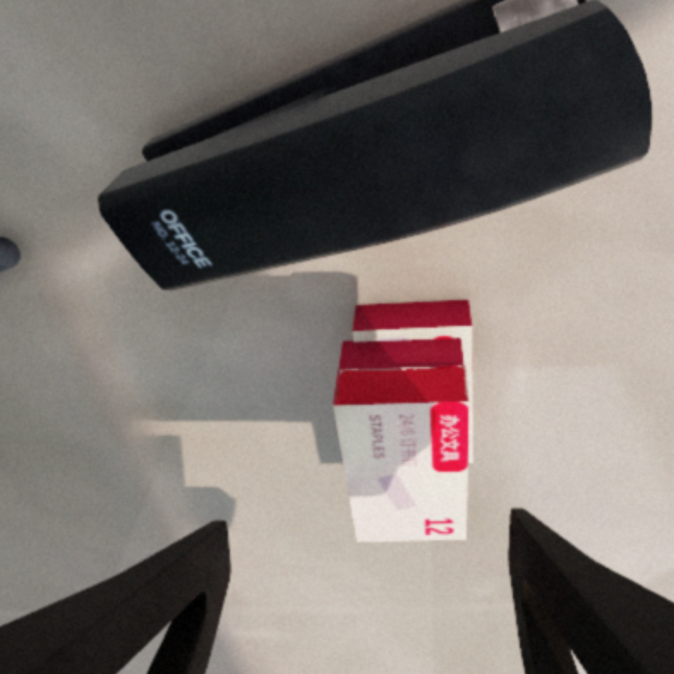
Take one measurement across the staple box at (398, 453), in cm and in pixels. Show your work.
Real span ≈ 3.8 cm
Opposite edges: (341, 455), (468, 452)
Apparent span = √((468 - 341)² + (455 - 452)²) = 127 px
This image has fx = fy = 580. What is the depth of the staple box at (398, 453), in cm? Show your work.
Depth = focal length · real span / apparent span = 580 · 3.8 / 127 = 17.4 cm
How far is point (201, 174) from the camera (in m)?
0.122
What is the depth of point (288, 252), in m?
0.129
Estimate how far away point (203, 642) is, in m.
0.112
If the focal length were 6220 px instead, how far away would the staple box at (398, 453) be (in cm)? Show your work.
Depth = focal length · real span / apparent span = 6220 · 3.8 / 127 = 186.1 cm
